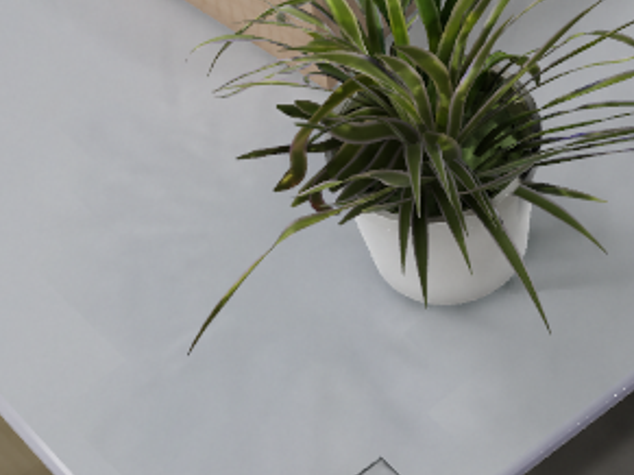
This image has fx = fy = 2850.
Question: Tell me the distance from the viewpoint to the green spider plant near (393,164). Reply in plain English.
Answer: Close to 1.97 m.

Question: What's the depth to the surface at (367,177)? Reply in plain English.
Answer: Close to 1.93 m.

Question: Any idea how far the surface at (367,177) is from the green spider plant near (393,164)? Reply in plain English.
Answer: 0.04 m or so.

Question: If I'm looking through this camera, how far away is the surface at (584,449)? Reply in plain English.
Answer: Approximately 2.34 m.

